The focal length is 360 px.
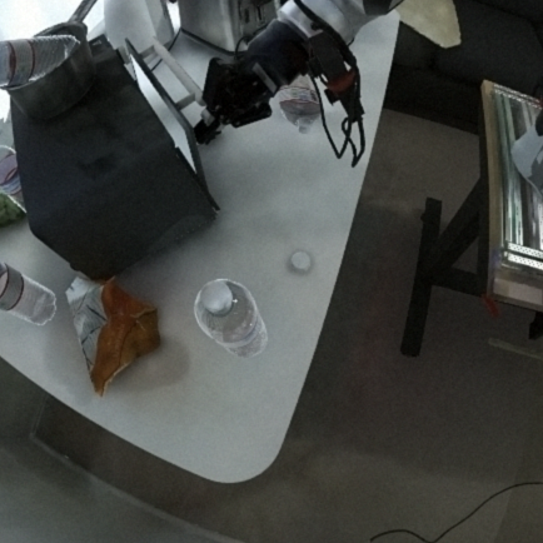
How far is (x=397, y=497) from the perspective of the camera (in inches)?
40.00

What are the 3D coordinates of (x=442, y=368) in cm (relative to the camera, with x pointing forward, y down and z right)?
(116.3, 35.9, 60.1)

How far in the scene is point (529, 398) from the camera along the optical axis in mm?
1082

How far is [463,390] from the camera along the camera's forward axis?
1.126 metres

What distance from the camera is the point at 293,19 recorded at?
32.6cm

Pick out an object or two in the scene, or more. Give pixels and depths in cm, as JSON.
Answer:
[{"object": "saucepan", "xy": [49, 96], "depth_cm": 37.3}, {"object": "water bottle", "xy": [239, 330], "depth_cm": 35.1}, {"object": "black toaster oven", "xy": [93, 183], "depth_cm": 36.4}, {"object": "orange snack bag", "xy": [104, 305], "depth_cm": 45.4}]

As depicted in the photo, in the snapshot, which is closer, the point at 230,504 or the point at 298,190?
the point at 298,190

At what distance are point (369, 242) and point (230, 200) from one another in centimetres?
88.9

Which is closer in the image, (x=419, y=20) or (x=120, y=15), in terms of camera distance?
(x=120, y=15)

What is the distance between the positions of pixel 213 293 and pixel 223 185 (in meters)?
0.319

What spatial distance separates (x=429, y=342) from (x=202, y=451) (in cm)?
100.0

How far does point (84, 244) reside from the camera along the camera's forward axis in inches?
16.55

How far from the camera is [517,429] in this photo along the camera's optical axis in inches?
41.22

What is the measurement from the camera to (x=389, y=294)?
1275 mm

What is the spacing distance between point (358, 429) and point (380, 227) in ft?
2.515

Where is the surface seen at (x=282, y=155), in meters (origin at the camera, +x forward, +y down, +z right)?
(0.612, -0.203, 0.018)

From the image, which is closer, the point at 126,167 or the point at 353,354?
the point at 126,167

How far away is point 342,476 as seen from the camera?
3.481 feet
